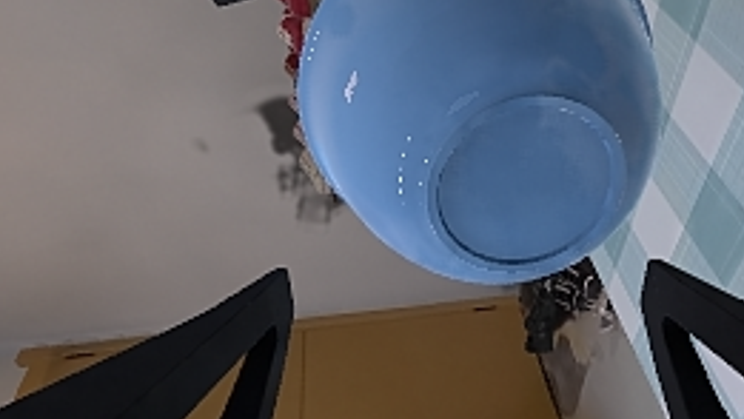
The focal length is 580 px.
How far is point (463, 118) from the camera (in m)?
0.19
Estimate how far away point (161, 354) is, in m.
0.09
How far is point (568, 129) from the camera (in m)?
0.20
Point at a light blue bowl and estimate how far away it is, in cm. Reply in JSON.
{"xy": [488, 69], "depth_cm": 18.6}
